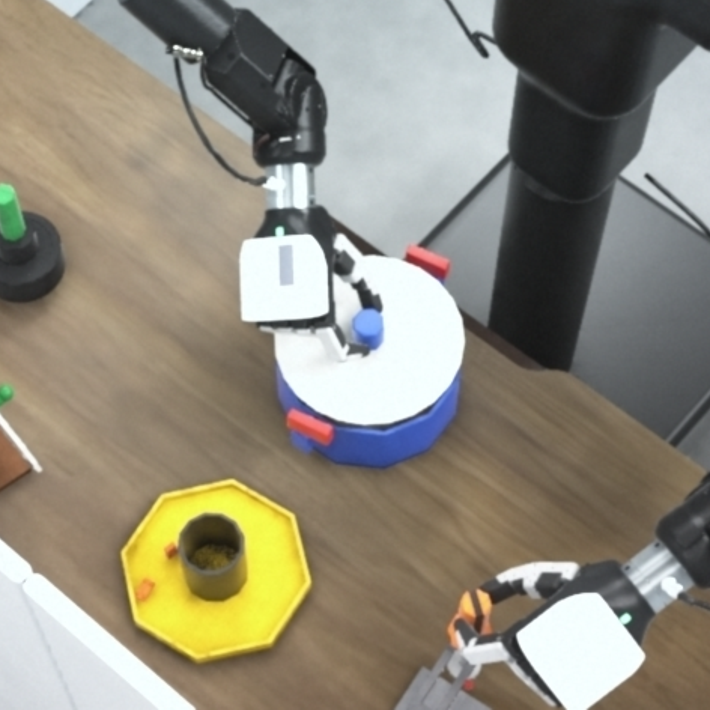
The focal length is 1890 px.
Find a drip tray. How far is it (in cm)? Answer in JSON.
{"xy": [262, 581], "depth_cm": 187.2}
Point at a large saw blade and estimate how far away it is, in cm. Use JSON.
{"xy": [17, 444], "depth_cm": 180.4}
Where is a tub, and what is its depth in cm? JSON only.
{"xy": [406, 439], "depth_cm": 188.1}
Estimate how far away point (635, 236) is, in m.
2.646
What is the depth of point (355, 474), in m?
1.922
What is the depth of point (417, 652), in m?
1.832
